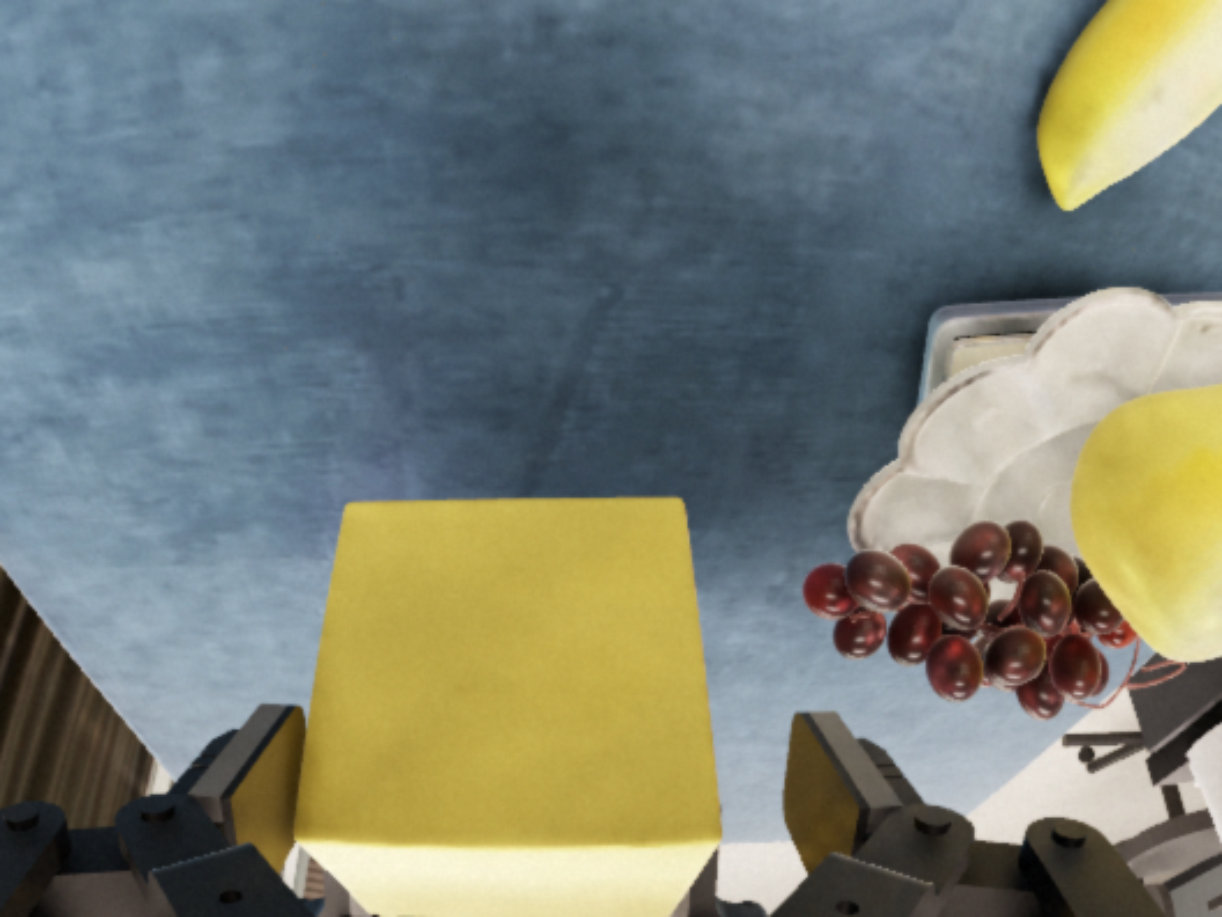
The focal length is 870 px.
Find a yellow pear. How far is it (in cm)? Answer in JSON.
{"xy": [1220, 471], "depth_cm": 16.6}
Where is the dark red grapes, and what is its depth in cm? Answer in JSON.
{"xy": [1061, 649], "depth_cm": 25.4}
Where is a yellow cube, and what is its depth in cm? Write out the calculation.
Position in the image: (549, 663)
Endpoints: (310, 710), (710, 710)
Size in pixels = 710 - 310 = 400 px
True size: about 6.9 cm
Distance = focal length * true size / size in pixels = 870 * 6.9 / 400 = 15.0 cm
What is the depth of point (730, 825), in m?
0.606
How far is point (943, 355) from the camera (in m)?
0.237
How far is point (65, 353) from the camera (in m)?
0.246
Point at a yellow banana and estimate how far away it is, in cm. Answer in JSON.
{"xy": [1132, 59], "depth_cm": 14.0}
